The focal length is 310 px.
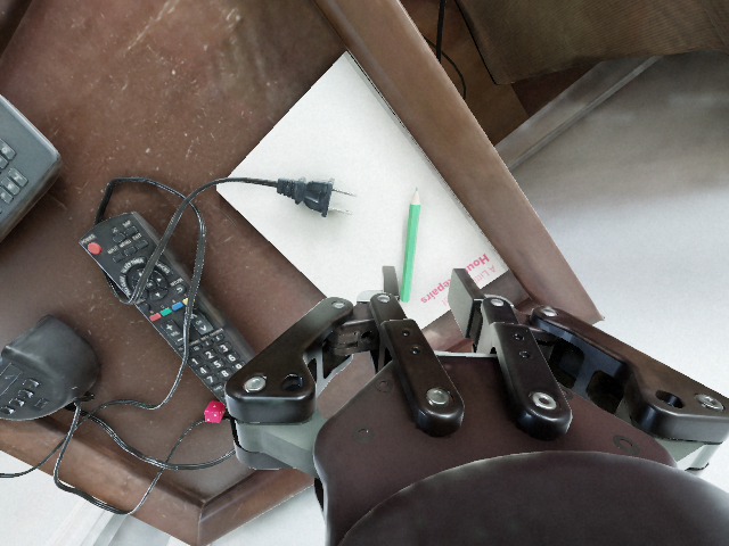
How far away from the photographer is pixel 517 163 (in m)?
0.651

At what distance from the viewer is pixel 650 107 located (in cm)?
47.4

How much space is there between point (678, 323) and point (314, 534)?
0.383 metres

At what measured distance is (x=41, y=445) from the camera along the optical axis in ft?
1.004

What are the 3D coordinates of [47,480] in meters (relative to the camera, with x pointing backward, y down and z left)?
(-1.031, 0.700, 1.068)

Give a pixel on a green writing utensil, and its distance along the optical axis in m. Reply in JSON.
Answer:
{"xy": [406, 298], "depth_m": 0.239}

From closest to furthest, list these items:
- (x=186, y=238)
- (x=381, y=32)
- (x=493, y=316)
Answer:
1. (x=493, y=316)
2. (x=381, y=32)
3. (x=186, y=238)

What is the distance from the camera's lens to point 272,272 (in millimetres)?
248

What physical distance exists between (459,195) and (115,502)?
1.535ft

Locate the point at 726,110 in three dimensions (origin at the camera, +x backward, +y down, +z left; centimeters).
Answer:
(-36.2, -19.2, -42.8)

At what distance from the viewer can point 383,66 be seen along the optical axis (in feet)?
0.571

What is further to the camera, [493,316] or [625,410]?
[493,316]

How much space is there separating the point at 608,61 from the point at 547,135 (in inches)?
11.07

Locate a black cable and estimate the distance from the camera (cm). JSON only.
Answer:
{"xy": [322, 189], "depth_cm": 19.8}

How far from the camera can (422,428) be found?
73 millimetres

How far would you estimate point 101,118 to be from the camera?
0.203 metres

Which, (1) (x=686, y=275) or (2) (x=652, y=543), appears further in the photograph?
(1) (x=686, y=275)

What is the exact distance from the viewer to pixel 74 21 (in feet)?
0.596

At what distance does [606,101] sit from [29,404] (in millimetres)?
932

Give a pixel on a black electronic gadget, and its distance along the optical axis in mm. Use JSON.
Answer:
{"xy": [38, 382], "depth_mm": 245}
